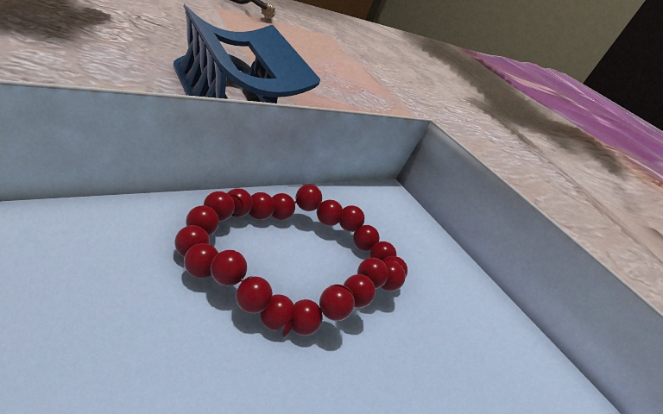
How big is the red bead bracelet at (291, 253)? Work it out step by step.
Real size ≈ 5.9 cm
Edges: (208, 195), (367, 305)
Size in pixels = sqrt((367 - 208)^2 + (305 - 195)^2) = 193 px
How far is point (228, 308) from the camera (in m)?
0.119
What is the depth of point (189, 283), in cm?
12.0
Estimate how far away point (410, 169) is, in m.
0.209
